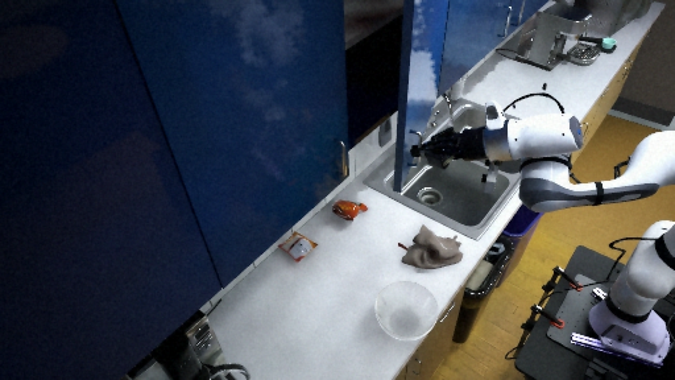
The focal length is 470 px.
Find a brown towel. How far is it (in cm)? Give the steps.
Location: (425, 247)
Edges: (398, 246), (460, 246)
Size in the image = 460 - 398 = 62 px
True size: about 22.9 cm
Depth = focal length * true size / size in the image = 470 * 22.9 / 62 = 173.6 cm
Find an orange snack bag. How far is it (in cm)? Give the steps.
Location: (343, 211)
Edges: (332, 207), (360, 212)
Size in the image = sqrt((360 - 332)^2 + (212 - 207)^2) = 28 px
True size: about 11.5 cm
Depth = focal length * true size / size in the image = 470 * 11.5 / 28 = 193.0 cm
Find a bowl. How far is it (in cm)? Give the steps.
Location: (413, 310)
Edges: (384, 287), (428, 332)
Size in the image = sqrt((428 - 384)^2 + (332 - 287)^2) = 63 px
True size: about 19.5 cm
Depth = focal length * true size / size in the image = 470 * 19.5 / 63 = 145.5 cm
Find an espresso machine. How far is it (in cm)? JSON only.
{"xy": [546, 56], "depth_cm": 256.6}
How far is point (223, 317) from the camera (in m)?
1.568
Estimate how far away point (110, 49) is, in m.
0.574
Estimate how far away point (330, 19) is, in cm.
87.9
